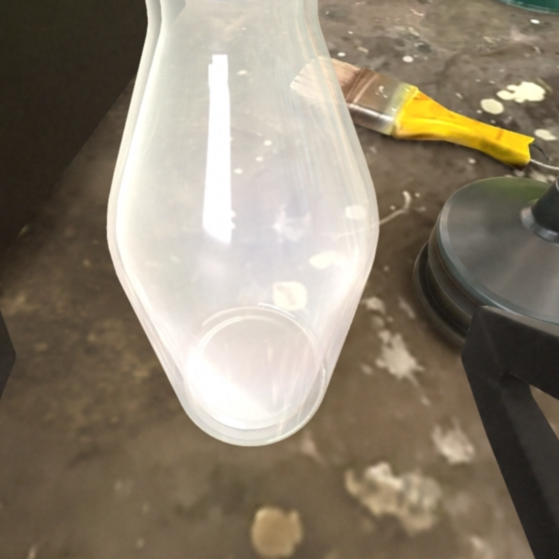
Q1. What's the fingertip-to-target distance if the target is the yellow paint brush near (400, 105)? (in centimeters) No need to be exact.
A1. About 26 cm

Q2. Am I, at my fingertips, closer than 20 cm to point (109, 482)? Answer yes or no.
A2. Yes

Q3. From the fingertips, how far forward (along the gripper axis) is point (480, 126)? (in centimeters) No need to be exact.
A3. About 22 cm

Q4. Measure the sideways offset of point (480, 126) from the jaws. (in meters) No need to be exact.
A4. Right by 0.15 m

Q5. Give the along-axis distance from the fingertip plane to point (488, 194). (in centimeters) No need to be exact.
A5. About 11 cm

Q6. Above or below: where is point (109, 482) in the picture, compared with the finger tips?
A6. Below

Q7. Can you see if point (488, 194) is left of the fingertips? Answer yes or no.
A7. No

